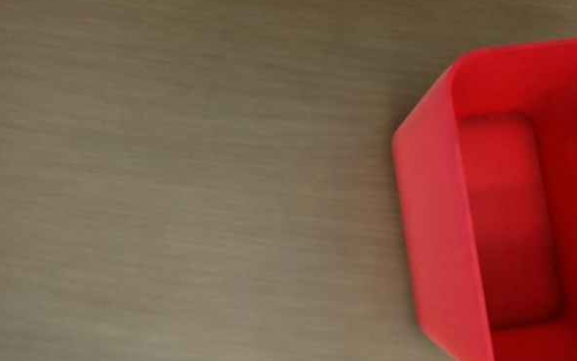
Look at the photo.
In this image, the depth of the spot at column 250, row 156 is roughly 0.323 meters.
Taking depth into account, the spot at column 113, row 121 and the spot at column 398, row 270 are 0.186 meters apart.
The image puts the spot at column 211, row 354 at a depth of 0.310 meters.
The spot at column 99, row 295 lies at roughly 0.312 meters from the camera.
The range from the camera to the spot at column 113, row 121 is 0.323 meters.
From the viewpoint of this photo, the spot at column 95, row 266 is 0.314 meters away.
